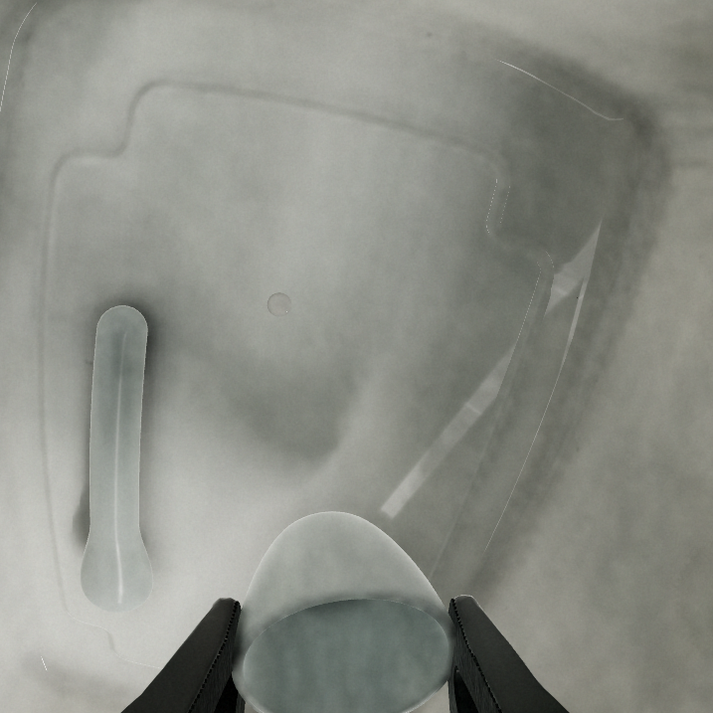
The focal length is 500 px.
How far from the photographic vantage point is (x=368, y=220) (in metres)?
0.12

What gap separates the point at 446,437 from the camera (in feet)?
0.47

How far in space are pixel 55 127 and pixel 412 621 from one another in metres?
0.15

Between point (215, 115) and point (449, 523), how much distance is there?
137 mm

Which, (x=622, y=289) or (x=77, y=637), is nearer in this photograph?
(x=622, y=289)

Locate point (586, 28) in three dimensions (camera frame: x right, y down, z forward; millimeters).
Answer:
(48, -72, 84)

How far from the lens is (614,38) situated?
0.272 feet

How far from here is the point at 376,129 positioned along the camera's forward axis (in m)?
0.11

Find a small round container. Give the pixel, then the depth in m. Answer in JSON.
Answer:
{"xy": [321, 601], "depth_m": 0.074}

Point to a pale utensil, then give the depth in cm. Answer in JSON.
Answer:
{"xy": [115, 400], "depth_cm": 11.7}

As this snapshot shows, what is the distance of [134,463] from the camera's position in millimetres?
127

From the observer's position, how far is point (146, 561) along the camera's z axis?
139 mm

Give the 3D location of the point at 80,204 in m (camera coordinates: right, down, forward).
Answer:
(-0.071, -0.042, 0.114)

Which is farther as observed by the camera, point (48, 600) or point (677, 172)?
point (48, 600)

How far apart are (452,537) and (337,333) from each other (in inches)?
3.19

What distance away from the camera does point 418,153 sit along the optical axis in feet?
0.38

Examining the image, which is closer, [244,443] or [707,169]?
[707,169]

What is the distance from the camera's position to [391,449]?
0.14m

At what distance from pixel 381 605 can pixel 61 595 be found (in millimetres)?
136
